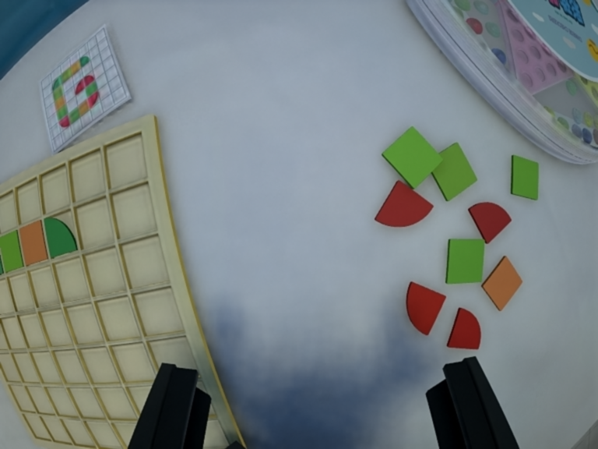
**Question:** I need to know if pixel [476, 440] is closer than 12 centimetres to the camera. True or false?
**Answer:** True

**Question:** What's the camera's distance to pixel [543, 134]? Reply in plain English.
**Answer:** Somewhere near 14.7 centimetres.

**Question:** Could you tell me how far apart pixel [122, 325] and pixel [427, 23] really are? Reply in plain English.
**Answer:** Straight line: 26.6 centimetres.

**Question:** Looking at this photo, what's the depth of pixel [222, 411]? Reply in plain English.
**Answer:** It's roughly 15.4 centimetres from the lens.

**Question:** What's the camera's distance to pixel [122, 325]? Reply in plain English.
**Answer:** It's roughly 15.3 centimetres from the lens.

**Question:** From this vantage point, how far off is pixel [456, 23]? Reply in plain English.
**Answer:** Roughly 13.3 centimetres.

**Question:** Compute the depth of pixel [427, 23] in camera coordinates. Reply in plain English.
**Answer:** Looks like 15.1 centimetres.

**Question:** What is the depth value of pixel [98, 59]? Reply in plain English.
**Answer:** Close to 14.9 centimetres.

